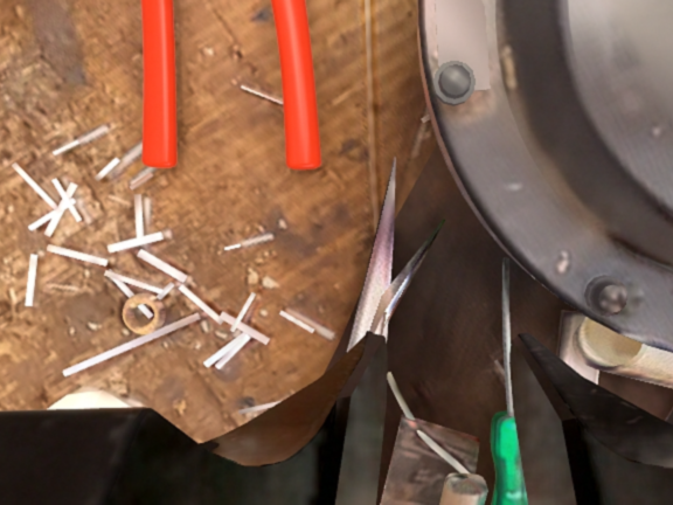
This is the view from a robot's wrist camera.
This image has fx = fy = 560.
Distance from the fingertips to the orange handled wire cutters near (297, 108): 9.0 cm.
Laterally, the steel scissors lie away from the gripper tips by 2.4 cm to the left.
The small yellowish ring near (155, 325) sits 10.8 cm from the gripper's fingertips.
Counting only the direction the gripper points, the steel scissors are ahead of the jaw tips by 3.0 cm.
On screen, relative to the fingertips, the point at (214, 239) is higher.
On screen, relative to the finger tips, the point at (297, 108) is higher.
